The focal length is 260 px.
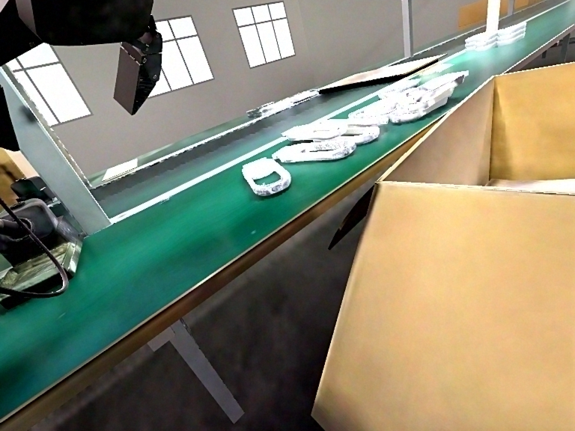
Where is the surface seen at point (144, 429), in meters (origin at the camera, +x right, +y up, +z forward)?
(-0.472, -0.706, 0.871)

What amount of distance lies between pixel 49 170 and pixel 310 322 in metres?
0.930

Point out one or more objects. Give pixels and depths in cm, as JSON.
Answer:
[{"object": "black cord", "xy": [7, 292], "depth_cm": 21.6}, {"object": "grey post", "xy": [78, 194], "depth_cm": 45.3}]

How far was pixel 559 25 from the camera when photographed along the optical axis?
3.706ft

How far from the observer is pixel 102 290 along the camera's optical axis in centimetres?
30.2

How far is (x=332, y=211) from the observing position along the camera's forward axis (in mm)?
1746

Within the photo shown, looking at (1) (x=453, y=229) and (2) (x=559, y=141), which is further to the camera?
(2) (x=559, y=141)

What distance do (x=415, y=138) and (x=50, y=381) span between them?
0.551 m

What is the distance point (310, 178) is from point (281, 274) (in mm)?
996

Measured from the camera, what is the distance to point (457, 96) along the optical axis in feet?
1.974

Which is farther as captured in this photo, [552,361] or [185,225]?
[185,225]

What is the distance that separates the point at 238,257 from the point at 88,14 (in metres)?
0.221

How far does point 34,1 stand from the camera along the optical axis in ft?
0.469

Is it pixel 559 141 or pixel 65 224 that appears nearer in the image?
pixel 65 224

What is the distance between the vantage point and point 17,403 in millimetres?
198

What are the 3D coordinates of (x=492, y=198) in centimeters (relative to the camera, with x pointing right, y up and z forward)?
(15.0, 1.2, 19.3)

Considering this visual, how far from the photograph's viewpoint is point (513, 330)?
0.532ft

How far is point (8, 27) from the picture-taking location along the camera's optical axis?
160 mm
